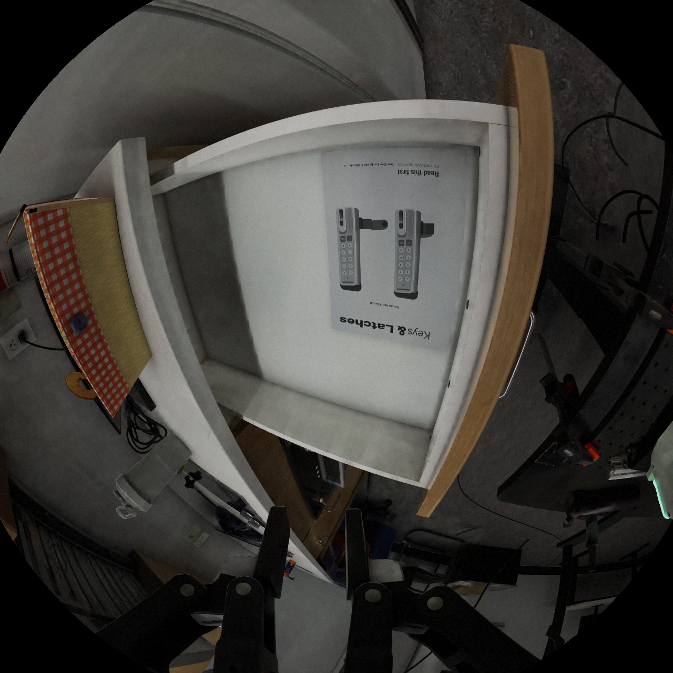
the box located at (90, 307) depth (from camera): 19 cm
3D dist the dark elongated cylinder located at (575, 506) to the shaker bottle located at (142, 476): 83 cm
the surface at (532, 203) vs the shaker bottle located at (142, 476) farther: The shaker bottle located at (142, 476)
nearer the camera, the instruction manual located at (370, 253) or the drawer located at (402, 399): The instruction manual
the surface at (619, 390) depth from viewpoint: 17 cm
the surface at (352, 159) depth: 22 cm
foreground pick, the surface at (112, 196) vs the dark elongated cylinder located at (575, 506): The surface at (112, 196)
greater camera distance (the surface at (51, 302), the surface at (323, 355)): The surface at (323, 355)
